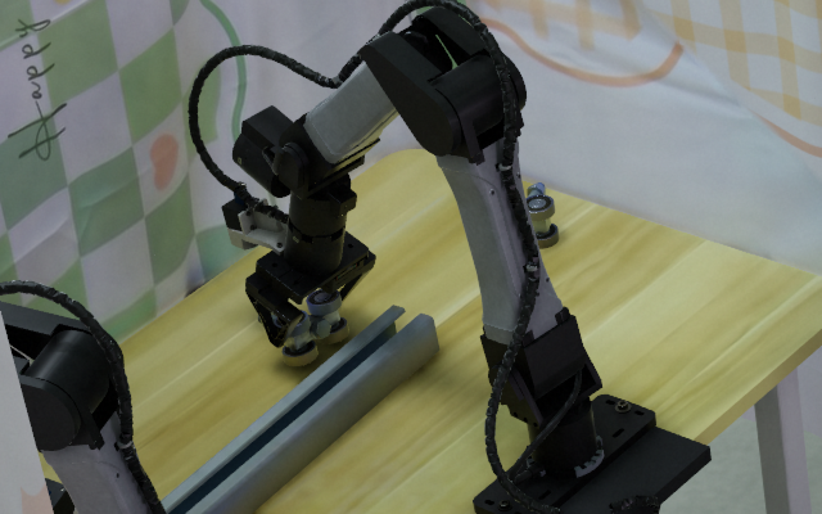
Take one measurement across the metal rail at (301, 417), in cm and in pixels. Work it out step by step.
Actual size ≈ 6.6 cm
Endpoints: (283, 396), (327, 448)
Size in pixels = √((327 − 283)² + (448 − 396)²) = 68 px
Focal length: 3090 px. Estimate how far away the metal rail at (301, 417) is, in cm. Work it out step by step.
Depth = focal length × actual size / size in pixels = 3090 × 6.6 / 68 = 299.9 cm
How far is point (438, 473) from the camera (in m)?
2.92
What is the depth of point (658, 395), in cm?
297.5
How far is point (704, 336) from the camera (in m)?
3.05
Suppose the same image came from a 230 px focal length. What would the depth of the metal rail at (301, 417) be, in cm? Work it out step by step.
Depth = focal length × actual size / size in pixels = 230 × 6.6 / 68 = 22.3 cm
